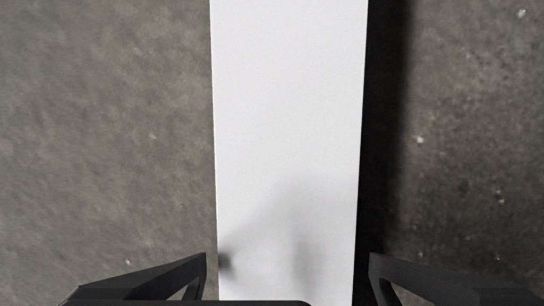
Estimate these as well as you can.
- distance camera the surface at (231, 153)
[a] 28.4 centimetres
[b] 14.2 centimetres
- [b] 14.2 centimetres
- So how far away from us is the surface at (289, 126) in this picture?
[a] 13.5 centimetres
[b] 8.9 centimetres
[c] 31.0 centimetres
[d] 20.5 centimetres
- [a] 13.5 centimetres
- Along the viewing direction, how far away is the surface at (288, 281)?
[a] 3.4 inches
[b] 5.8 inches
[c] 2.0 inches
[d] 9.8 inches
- [b] 5.8 inches
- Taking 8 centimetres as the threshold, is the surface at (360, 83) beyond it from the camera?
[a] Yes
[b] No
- [a] Yes
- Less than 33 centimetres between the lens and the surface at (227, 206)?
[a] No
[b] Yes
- [b] Yes
